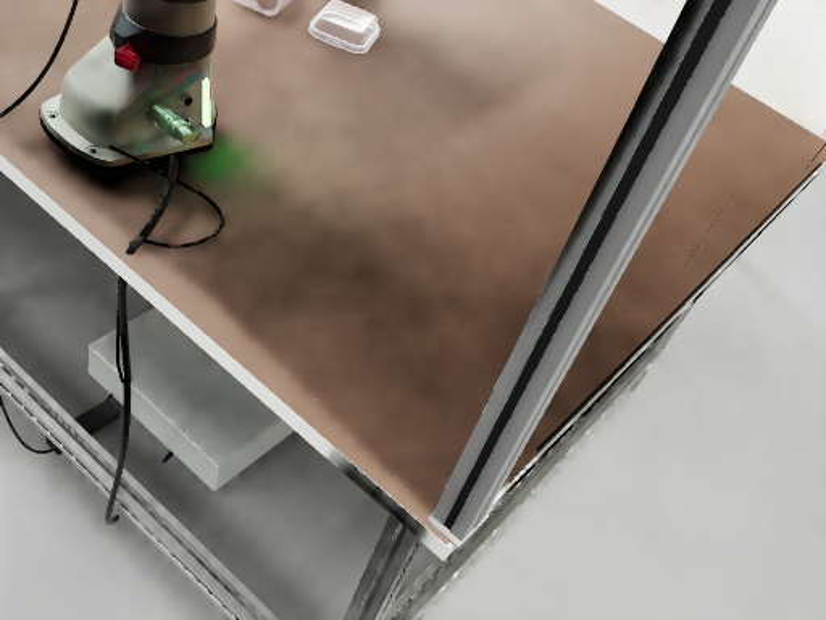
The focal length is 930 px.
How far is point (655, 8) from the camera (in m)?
1.95
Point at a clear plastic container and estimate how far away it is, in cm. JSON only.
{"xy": [352, 31], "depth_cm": 150.3}
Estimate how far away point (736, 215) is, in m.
1.47
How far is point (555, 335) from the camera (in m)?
0.73
